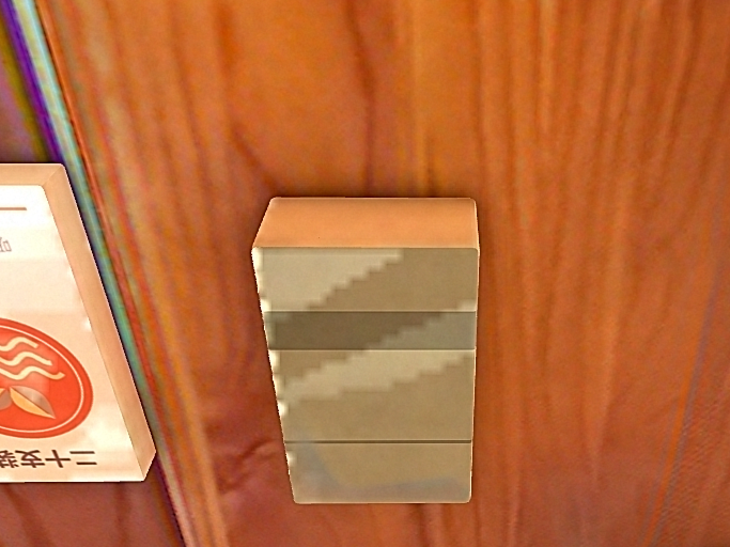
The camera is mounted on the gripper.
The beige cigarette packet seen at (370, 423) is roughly 5.1 cm across.
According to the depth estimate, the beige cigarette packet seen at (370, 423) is 20.1 cm from the camera.
